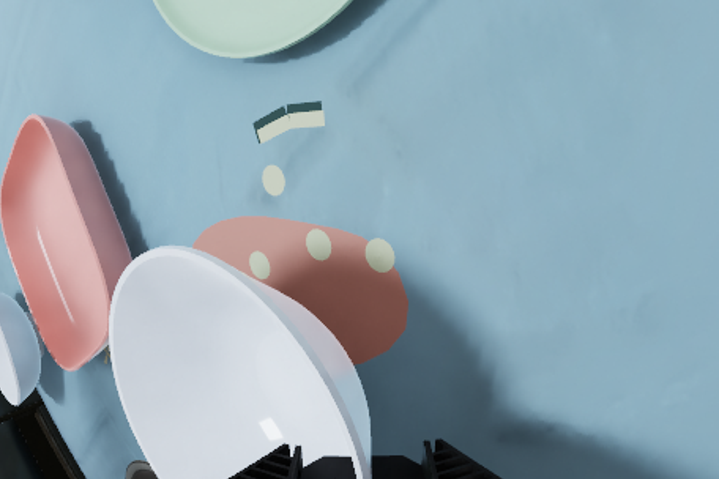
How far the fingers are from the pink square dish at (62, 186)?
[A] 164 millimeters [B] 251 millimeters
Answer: B
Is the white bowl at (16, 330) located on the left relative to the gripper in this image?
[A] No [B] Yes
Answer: B
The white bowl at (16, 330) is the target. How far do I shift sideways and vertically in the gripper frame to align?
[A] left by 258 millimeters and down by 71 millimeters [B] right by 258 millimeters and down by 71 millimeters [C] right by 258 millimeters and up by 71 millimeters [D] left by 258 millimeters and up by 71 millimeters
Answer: A
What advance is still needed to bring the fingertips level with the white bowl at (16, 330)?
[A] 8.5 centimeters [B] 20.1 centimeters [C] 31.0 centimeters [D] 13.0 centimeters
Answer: B
